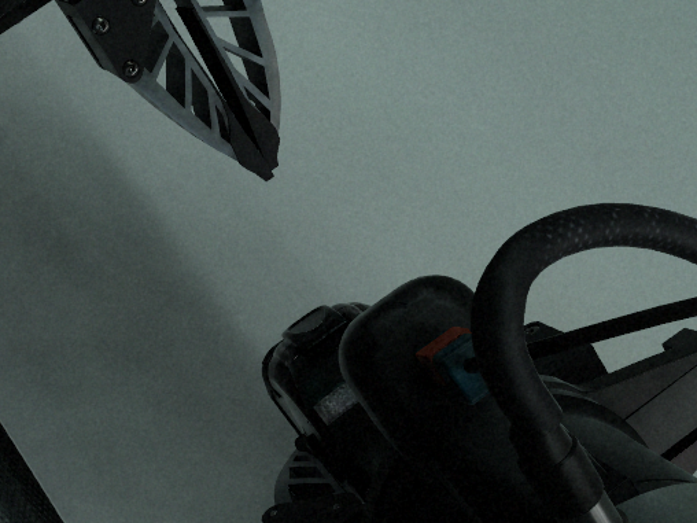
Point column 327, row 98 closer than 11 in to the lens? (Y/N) N.
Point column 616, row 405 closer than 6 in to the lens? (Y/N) N.
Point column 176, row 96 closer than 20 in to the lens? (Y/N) Y.
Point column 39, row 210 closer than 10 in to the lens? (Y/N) N.
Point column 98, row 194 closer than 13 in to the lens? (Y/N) N.
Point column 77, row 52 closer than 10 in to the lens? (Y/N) N.
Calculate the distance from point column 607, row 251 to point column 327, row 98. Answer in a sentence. Measured in 3D, the distance from point column 607, row 251 to point column 327, row 98 is 5.9 in.
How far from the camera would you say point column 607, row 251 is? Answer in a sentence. Measured from the camera, point column 607, row 251 is 20.3 in away.
